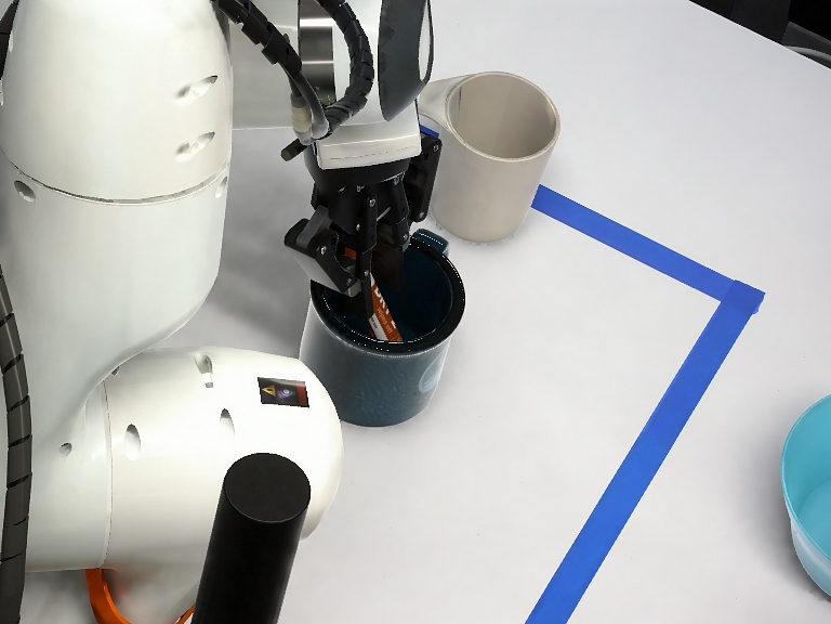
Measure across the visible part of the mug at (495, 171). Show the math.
Actual size ≈ 12.1 cm
Opposite edges: (483, 71), (503, 239)
Apparent size = √((503 − 483)² + (239 − 71)²) = 169 px
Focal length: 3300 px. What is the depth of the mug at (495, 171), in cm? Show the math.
Depth = focal length × actual size / apparent size = 3300 × 12.1 / 169 = 236.3 cm
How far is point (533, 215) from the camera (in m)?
2.378
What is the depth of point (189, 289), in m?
1.572
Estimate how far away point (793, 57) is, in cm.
252.9
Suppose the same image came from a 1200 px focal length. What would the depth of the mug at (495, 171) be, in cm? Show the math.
Depth = focal length × actual size / apparent size = 1200 × 12.1 / 169 = 85.9 cm
